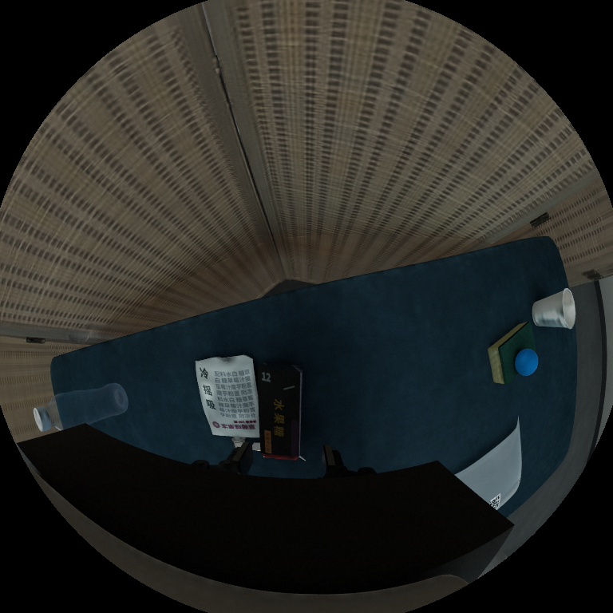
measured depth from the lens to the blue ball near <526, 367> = 21 cm.
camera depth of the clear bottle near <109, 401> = 23 cm.
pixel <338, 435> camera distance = 27 cm.
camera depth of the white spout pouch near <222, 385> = 26 cm.
